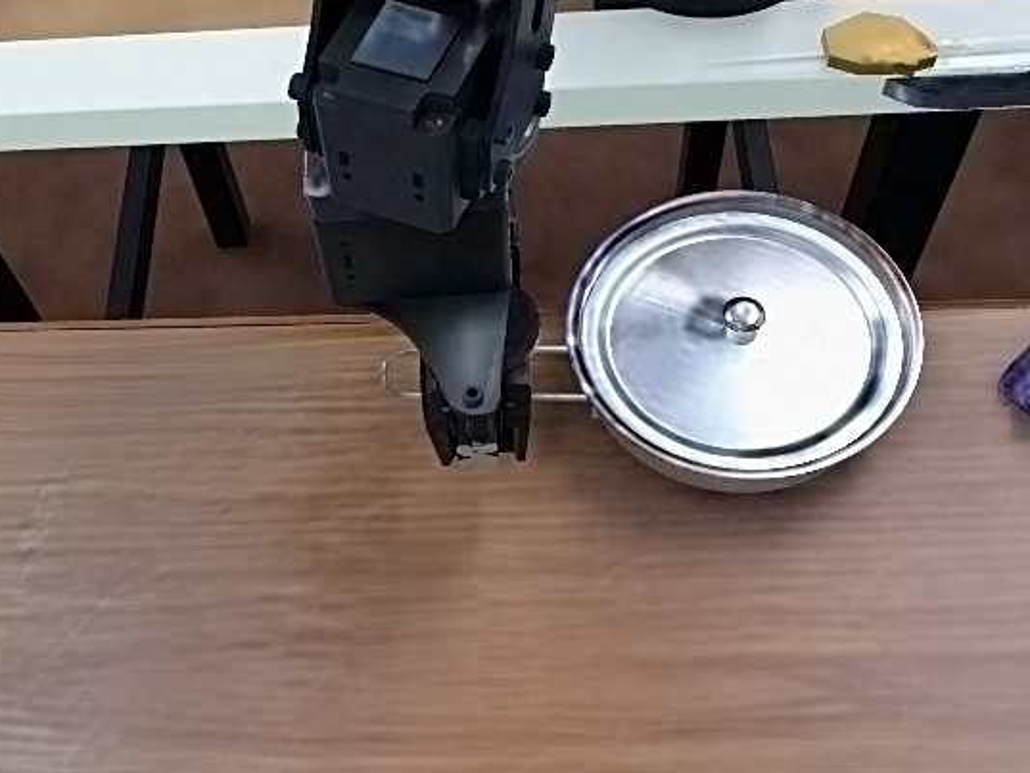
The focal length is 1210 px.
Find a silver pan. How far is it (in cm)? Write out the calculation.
Pixel: (674, 463)
Edge pixels: (590, 254), (891, 425)
Apparent size = √((891 − 590)² + (425 − 254)²) = 346 px
True size ≈ 10.7 cm
Distance = focal length × true size / apparent size = 1210 × 10.7 / 346 = 37.4 cm
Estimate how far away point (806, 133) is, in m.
1.316
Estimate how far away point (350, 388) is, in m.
0.407
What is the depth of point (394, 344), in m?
0.414
